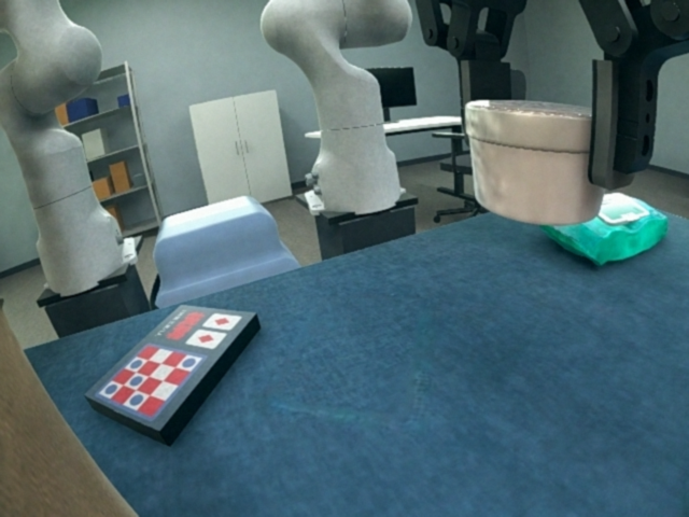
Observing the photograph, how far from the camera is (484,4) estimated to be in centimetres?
10.5

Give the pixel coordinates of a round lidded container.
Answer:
(549, 184)

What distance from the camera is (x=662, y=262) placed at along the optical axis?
32.2 cm

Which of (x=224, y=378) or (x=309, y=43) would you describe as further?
(x=309, y=43)

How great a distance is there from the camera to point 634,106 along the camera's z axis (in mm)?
67

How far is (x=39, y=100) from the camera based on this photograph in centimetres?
33.8

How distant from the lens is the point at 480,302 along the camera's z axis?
0.320 m

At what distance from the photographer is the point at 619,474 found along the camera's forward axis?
134 millimetres

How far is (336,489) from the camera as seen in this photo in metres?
0.169

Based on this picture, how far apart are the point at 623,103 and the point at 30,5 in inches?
24.65

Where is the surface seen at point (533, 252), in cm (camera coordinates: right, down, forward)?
(23.0, -0.7, 39.6)

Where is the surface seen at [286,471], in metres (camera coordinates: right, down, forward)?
(-0.034, 0.125, 0.183)

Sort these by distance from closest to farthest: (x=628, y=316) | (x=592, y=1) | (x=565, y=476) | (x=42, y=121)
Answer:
1. (x=592, y=1)
2. (x=565, y=476)
3. (x=628, y=316)
4. (x=42, y=121)

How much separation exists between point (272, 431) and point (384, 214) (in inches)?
17.28

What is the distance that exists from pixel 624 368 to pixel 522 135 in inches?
9.01

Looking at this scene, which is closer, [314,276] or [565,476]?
[565,476]

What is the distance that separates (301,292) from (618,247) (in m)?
0.374

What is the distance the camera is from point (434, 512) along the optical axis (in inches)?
5.84
